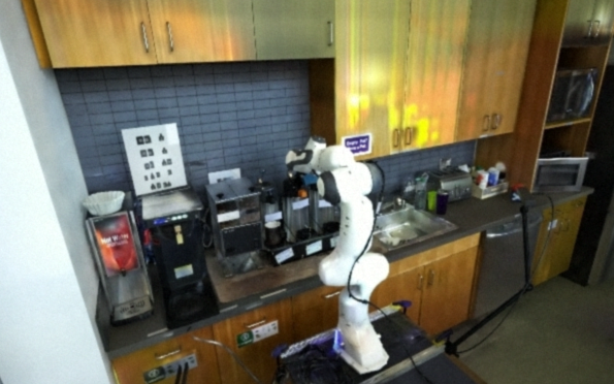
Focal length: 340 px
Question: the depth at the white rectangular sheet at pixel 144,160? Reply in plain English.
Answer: Looks like 1.44 m.

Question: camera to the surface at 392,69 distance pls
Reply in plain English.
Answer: The depth is 1.85 m.

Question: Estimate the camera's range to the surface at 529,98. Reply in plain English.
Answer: Roughly 2.36 m.

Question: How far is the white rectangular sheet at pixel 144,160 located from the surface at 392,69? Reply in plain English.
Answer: approx 1.34 m

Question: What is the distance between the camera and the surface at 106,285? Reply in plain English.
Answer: Approximately 1.44 m.

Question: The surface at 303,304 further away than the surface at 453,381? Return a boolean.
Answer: true

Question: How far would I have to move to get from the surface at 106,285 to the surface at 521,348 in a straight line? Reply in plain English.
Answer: roughly 2.53 m

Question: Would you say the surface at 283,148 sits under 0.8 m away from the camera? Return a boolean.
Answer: false

